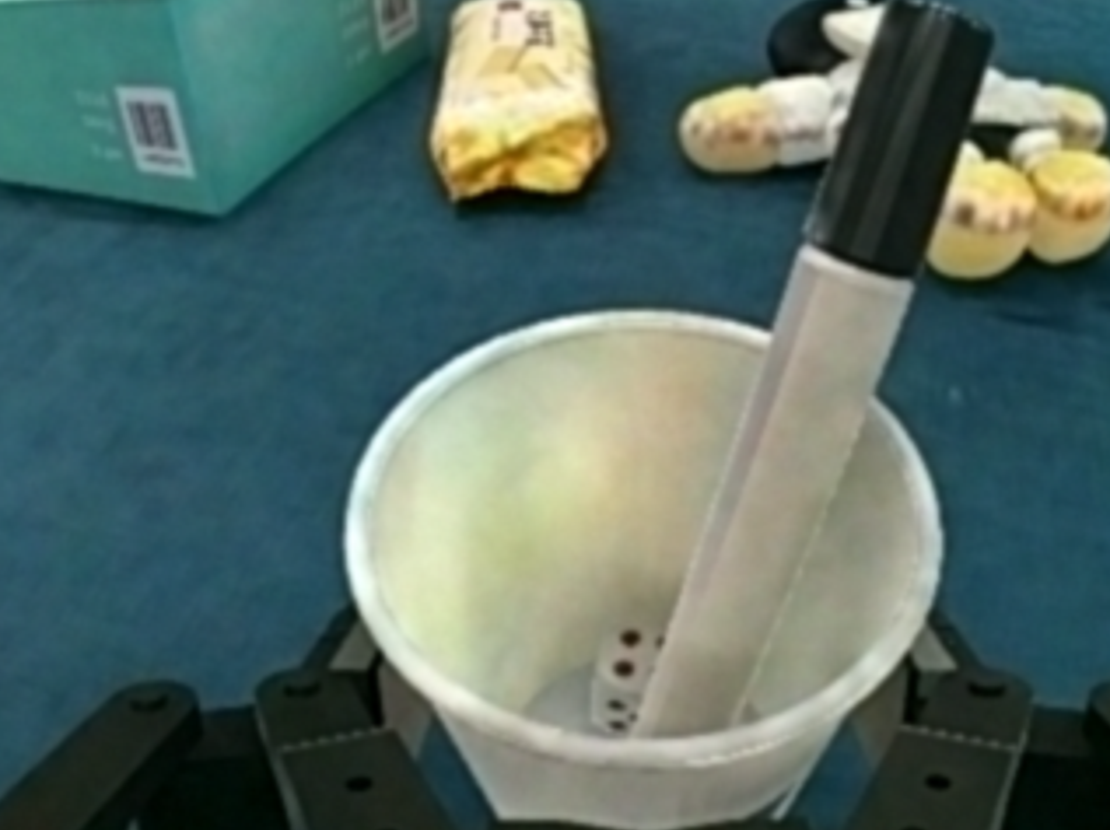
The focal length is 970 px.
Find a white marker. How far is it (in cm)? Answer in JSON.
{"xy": [747, 520], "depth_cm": 13.0}
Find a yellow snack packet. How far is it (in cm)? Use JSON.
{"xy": [509, 78], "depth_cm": 35.4}
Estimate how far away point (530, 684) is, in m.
0.185
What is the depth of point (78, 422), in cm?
26.0
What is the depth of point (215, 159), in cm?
32.6
